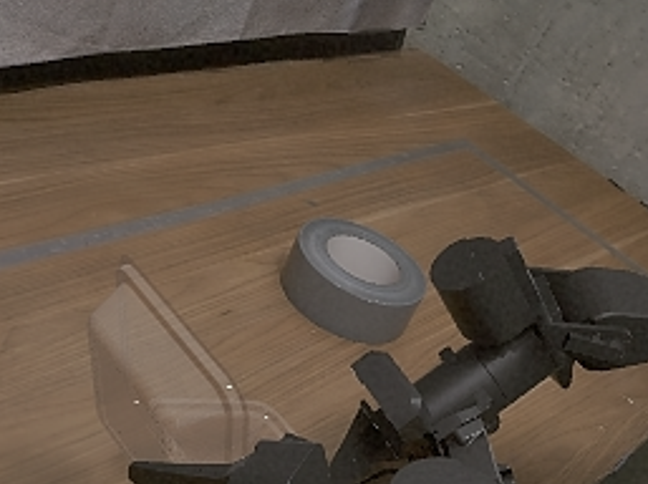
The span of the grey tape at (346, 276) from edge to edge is 13.6 cm.
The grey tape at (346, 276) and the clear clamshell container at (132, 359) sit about 45.5 cm from each other.
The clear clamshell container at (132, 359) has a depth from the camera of 62.3 cm.
